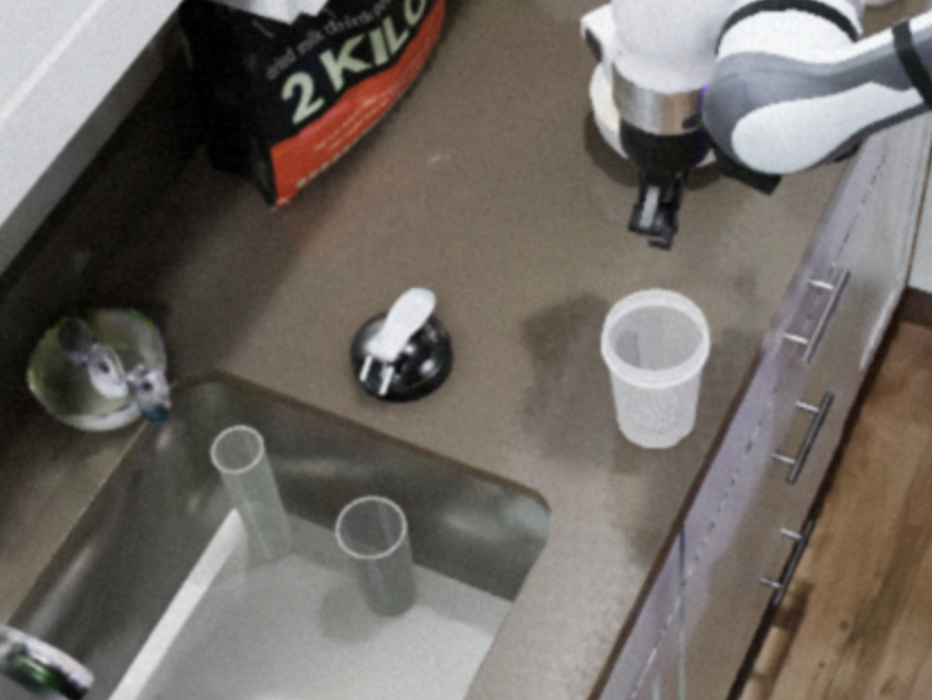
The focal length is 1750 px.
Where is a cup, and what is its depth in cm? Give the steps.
Pixel: (660, 352)
Opposite edges: (655, 290), (655, 447)
Size in pixels = 447 - 290 = 157 px
Real size ~ 14.6 cm
Distance = focal length * real size / size in pixels = 1750 * 14.6 / 157 = 162.7 cm
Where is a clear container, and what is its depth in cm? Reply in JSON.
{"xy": [275, 539], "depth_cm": 176.4}
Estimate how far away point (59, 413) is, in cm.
157.4
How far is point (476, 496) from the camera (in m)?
1.62
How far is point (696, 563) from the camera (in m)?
1.75
